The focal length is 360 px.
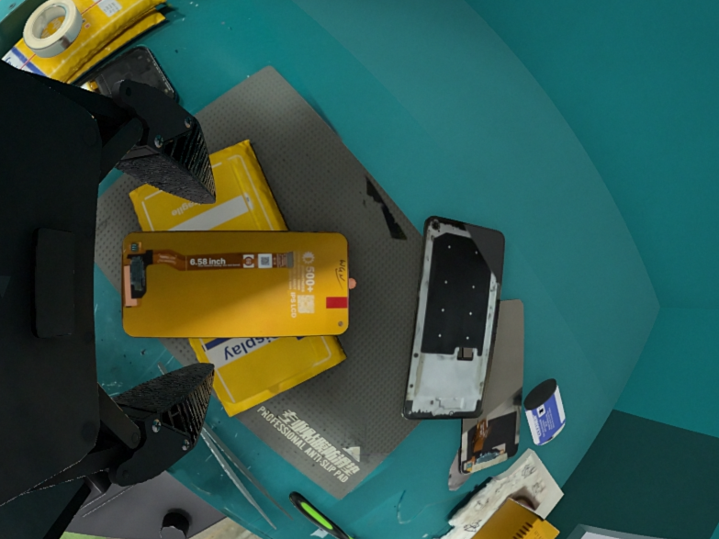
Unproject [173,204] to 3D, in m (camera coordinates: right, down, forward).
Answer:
(-0.125, -0.045, 0.215)

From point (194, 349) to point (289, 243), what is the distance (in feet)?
0.319

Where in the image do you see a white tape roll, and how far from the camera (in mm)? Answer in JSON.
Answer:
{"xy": [62, 8], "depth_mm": 151}

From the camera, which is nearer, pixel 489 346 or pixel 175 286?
pixel 175 286

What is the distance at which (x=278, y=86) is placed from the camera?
0.245 m

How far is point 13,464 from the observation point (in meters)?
0.035

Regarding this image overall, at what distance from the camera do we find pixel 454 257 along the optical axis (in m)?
0.276

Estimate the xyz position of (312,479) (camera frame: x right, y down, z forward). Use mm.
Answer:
(-36, 162, 239)

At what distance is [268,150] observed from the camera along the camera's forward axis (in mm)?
241

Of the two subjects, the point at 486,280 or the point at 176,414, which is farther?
the point at 486,280

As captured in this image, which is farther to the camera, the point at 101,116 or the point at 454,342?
the point at 454,342

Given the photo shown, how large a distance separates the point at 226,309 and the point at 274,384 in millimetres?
60

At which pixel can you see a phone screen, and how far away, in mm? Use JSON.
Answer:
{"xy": [159, 287], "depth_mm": 208}

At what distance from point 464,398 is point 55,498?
0.544 metres

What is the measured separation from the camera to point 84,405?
0.058 meters

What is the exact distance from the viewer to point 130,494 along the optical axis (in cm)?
47.8

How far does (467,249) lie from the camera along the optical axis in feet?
0.915

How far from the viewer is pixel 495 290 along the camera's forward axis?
0.284m

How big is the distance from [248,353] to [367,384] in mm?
91

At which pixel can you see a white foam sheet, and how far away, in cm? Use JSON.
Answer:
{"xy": [523, 490], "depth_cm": 29.3}
